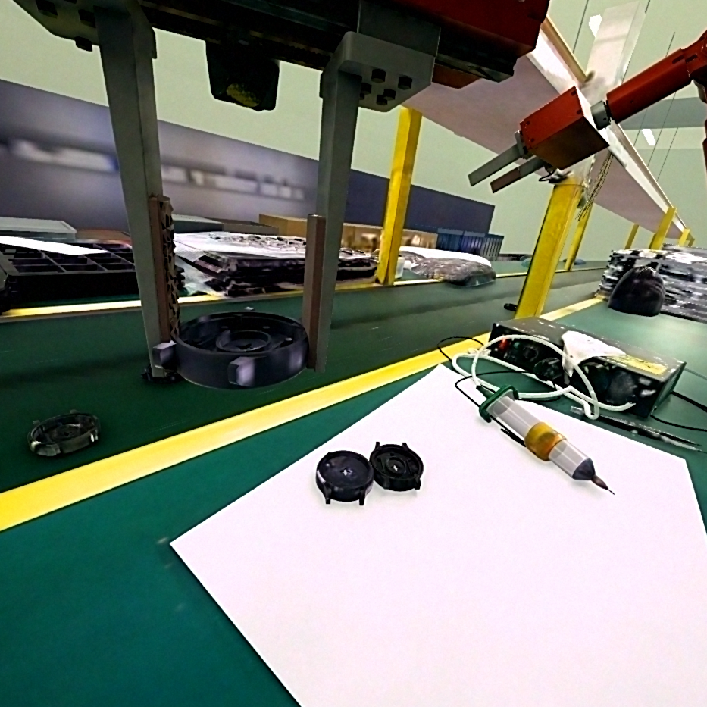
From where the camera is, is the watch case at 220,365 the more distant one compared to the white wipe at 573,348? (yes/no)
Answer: No
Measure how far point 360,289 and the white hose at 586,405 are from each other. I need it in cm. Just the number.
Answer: 71.4
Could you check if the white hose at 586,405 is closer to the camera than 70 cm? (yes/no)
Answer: Yes
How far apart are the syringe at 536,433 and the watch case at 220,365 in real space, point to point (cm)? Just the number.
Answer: 34.5
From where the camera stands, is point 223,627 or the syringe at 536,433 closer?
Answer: point 223,627
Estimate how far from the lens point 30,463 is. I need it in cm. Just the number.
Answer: 29.1
